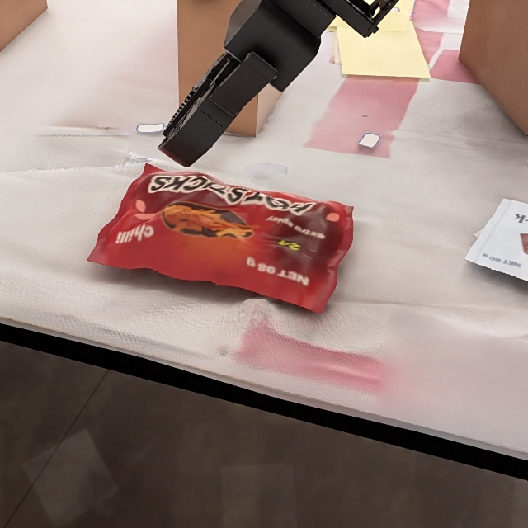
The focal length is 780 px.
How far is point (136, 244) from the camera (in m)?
0.644
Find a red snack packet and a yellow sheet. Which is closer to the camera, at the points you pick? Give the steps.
Red snack packet: at (262, 251), depth ≈ 63.2 cm
Yellow sheet: at (393, 55), depth ≈ 103.7 cm
Comparison: 63.2 < 103.7
Answer: red snack packet
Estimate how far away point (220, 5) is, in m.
0.783
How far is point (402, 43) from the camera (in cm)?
107.1
